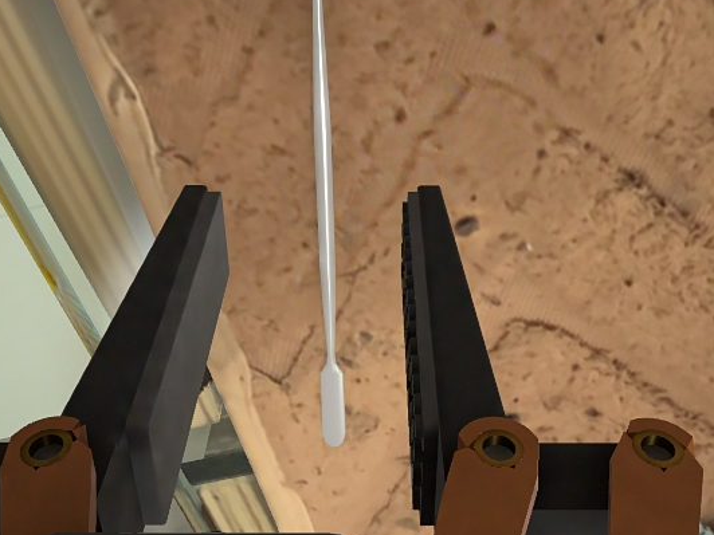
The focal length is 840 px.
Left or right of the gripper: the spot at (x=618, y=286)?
right
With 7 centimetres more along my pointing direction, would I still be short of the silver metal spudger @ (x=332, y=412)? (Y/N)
N
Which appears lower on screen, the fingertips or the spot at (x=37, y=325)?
the spot at (x=37, y=325)
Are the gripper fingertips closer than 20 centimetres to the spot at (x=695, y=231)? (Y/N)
Y
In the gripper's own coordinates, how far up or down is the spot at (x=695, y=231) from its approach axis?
down 3.4 centimetres
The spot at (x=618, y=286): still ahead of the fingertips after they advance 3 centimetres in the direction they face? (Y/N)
Y
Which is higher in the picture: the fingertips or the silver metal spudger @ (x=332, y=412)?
the fingertips
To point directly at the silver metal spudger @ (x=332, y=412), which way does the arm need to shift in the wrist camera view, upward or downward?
down
